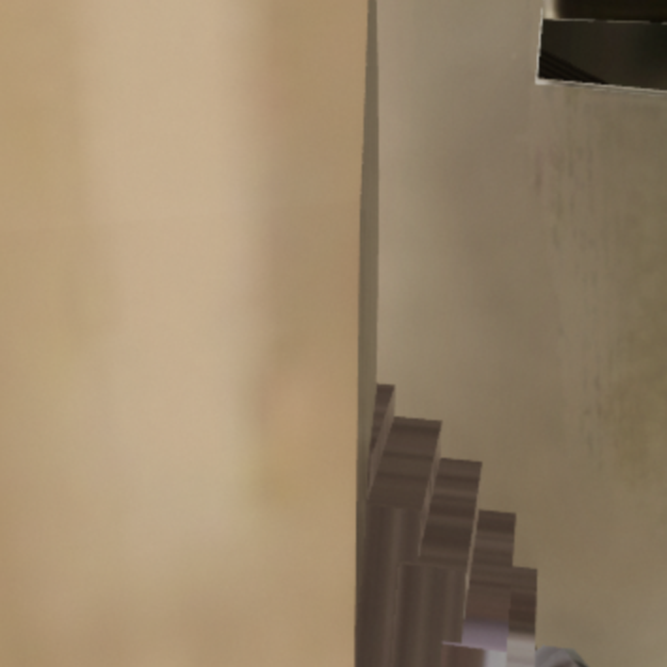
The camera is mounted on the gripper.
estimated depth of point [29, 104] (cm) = 9.6
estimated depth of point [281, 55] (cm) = 9.9
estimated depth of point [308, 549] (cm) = 11.7
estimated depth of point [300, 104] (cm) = 10.0
